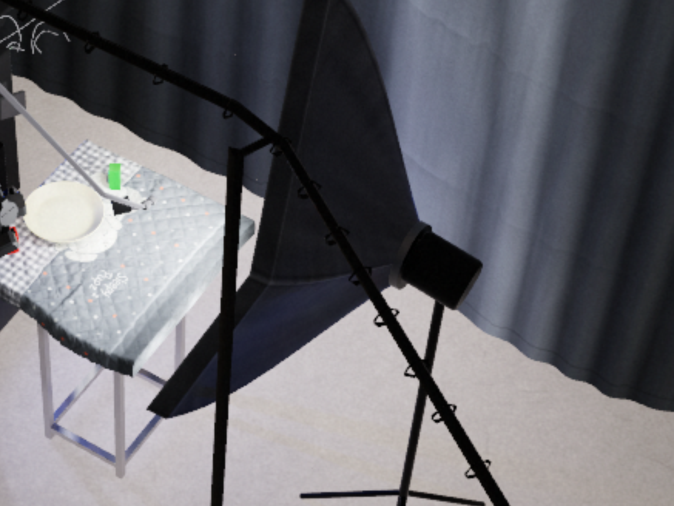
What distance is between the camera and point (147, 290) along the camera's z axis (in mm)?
4353

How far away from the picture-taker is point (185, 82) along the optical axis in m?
2.646

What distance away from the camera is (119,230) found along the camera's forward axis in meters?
4.470

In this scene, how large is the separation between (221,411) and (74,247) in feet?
4.944

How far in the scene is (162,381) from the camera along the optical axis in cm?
503.9

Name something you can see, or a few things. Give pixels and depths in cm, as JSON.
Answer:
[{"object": "cream plate", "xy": [57, 215], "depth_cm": 448.4}]

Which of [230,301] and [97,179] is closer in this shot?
[230,301]

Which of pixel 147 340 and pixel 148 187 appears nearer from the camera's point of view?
pixel 147 340

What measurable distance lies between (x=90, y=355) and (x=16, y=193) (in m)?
0.419

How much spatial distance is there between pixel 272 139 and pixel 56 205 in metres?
2.005

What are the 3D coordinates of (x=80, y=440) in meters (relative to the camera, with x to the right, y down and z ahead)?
(-0.681, 0.498, 4.893)

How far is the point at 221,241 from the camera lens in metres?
4.472

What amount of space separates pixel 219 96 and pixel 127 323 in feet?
5.679

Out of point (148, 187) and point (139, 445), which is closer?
point (148, 187)

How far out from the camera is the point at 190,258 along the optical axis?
14.532 feet

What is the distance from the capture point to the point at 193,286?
437.5 centimetres

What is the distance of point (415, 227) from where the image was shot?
12.968 ft

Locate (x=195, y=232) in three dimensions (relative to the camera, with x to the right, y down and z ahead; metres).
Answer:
(-0.346, -0.051, 4.484)
